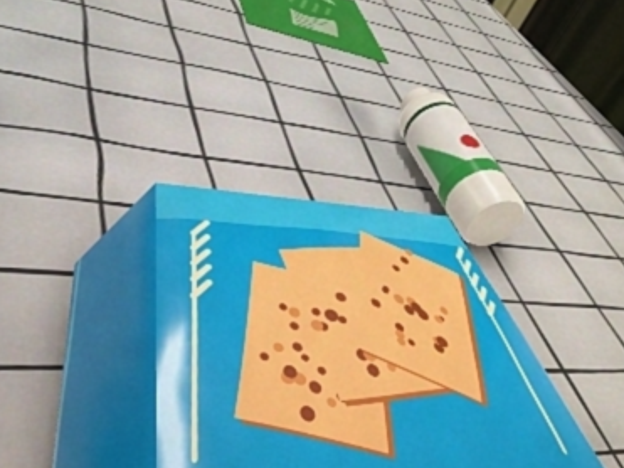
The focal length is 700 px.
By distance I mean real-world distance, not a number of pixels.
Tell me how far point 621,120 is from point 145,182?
1101 millimetres

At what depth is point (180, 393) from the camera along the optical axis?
162 mm

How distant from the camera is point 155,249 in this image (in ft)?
0.64

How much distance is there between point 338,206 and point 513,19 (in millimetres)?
1171

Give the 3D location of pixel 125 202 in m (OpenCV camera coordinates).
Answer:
(-0.071, -0.012, 0.270)

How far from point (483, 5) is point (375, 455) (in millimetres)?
561

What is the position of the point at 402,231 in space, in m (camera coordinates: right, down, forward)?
(0.032, -0.001, 0.243)

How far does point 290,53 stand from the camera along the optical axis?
1.376 feet

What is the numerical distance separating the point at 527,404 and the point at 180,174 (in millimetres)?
168

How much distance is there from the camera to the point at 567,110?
527 mm

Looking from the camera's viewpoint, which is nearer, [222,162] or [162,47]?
[222,162]

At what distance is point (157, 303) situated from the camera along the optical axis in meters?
0.18

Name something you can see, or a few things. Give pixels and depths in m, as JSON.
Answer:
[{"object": "green packet", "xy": [328, 27], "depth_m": 0.456}, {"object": "white bottle", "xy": [431, 145], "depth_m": 0.352}]

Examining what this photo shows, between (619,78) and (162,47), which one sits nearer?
(162,47)

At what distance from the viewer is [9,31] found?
32.5 centimetres

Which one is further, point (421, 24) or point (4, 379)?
point (421, 24)

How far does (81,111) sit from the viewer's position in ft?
0.99

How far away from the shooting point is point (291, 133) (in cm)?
35.3
